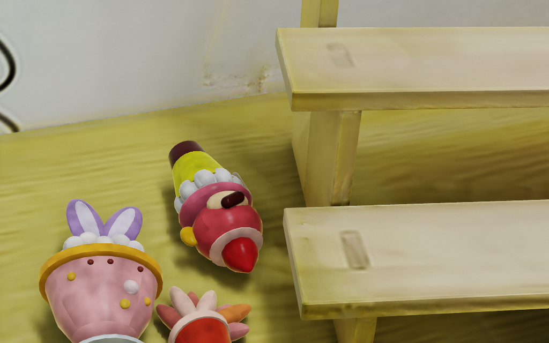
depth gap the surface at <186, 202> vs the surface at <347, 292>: 7.5 cm
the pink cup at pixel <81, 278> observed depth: 32.8 cm
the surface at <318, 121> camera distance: 39.0 cm
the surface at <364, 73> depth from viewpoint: 34.0 cm
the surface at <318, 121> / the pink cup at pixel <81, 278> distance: 13.9 cm
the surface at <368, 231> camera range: 34.4 cm
